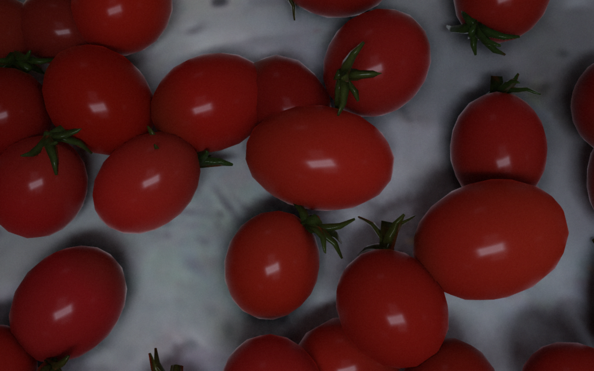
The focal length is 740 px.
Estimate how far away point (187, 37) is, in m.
0.214
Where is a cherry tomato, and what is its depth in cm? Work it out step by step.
Position in the image: (60, 318)
Edges: (17, 340), (120, 265)
Apparent size = √((120 - 17)² + (340 - 265)²) = 127 px
Physical size ≈ 2.9 cm
Depth = focal length · physical size / apparent size = 740 · 2.9 / 127 = 16.9 cm
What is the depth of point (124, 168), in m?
0.181
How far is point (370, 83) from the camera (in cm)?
18.4
